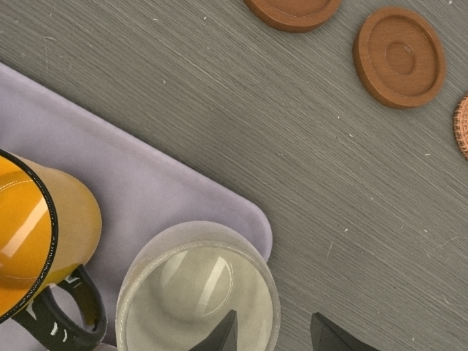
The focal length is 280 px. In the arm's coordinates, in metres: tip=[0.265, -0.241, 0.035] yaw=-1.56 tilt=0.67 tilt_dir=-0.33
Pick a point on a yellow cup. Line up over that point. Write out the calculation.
Yellow cup: pixel (40, 226)
Going straight down, the gripper lands at: (230, 262)
Gap right in the image ~ -0.133 m
Gap up in the image ~ 0.031 m
Image right, in the arm's axes = (cos(yaw), sin(yaw)) = (cos(-1.56), sin(-1.56)) = (0.011, -1.000)
Image up, in the arm's axes = (-sin(yaw), cos(yaw)) = (1.000, 0.011)
Move = gap right * image right + gap up * image up = -0.133 * (0.011, -1.000) + 0.031 * (1.000, 0.011) = (0.030, 0.133) m
Goal = tip + move = (0.265, -0.241) + (0.030, 0.133) = (0.295, -0.108) m
Length of the move = sqrt(0.030**2 + 0.133**2) = 0.136 m
Lined up already (within 0.02 m)? 0.136 >= 0.02, so no
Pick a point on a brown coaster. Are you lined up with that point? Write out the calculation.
Brown coaster: pixel (394, 57)
Going straight down, the gripper lands at: (230, 262)
Gap right in the image ~ 0.175 m
Gap up in the image ~ 0.202 m
Image right, in the arm's axes = (cos(yaw), sin(yaw)) = (cos(-1.56), sin(-1.56)) = (0.011, -1.000)
Image up, in the arm's axes = (-sin(yaw), cos(yaw)) = (1.000, 0.011)
Move = gap right * image right + gap up * image up = 0.175 * (0.011, -1.000) + 0.202 * (1.000, 0.011) = (0.204, -0.173) m
Goal = tip + move = (0.265, -0.241) + (0.204, -0.173) = (0.469, -0.414) m
Length of the move = sqrt(0.204**2 + (-0.173)**2) = 0.267 m
Lined up (within 0.02 m)? 0.267 >= 0.02, so no
